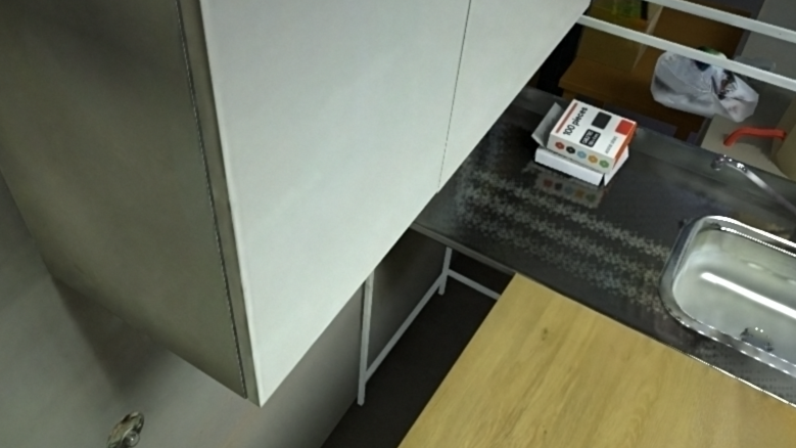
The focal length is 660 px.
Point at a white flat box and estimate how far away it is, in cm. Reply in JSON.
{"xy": [574, 168], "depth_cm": 159.4}
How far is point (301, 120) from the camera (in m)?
0.485
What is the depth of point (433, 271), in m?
2.402
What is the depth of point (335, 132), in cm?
54.0
